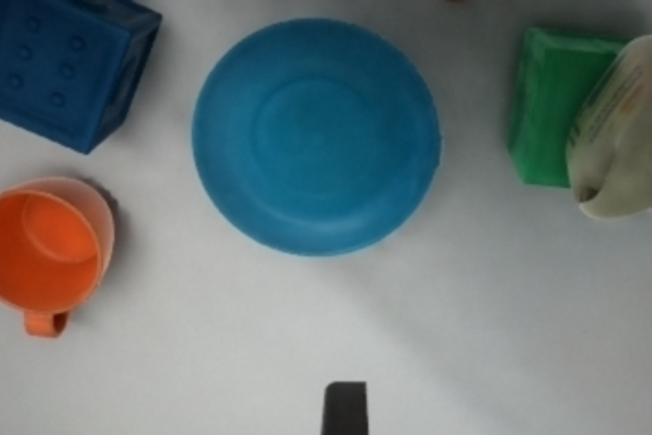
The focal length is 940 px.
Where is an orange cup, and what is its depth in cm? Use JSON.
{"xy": [48, 273], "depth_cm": 44.1}
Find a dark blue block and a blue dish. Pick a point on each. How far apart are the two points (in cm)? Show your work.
Dark blue block: at (69, 89), depth ≈ 36.9 cm
Blue dish: at (315, 153), depth ≈ 38.0 cm
Offset in the image plane ≈ 9.9 cm
Depth offset = 38.0 - 36.9 = 1.1 cm
Straight-line distance = sqrt(offset in the image plane^2 + depth offset^2) = sqrt(9.9^2 + 1.1^2) = 10.0 cm
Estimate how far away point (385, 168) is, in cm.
38.2
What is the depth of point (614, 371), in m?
0.46
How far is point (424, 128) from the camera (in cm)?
37.2
